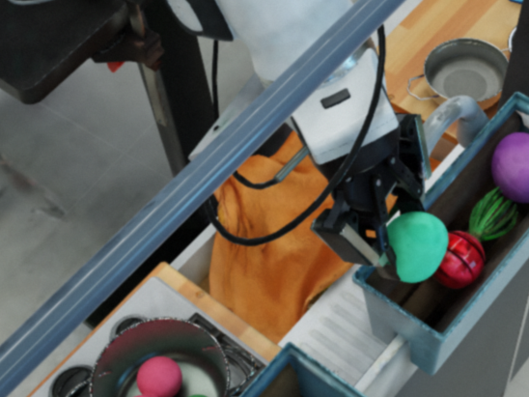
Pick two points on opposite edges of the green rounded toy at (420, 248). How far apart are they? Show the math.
Actual size ~ 5.7 cm
Opposite edges: (411, 211), (428, 277)
Size in pixels = sqrt((428 - 411)**2 + (277 - 211)**2) = 68 px
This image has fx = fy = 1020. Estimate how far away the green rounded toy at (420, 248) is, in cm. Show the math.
Depth = focal length * actual size / size in pixels = 1020 * 5.7 / 68 = 85.5 cm
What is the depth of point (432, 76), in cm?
122.4
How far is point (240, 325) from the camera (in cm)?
106.8
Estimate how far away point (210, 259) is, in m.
1.180
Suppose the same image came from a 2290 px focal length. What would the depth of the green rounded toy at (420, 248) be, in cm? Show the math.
Depth = focal length * actual size / size in pixels = 2290 * 5.7 / 68 = 192.0 cm
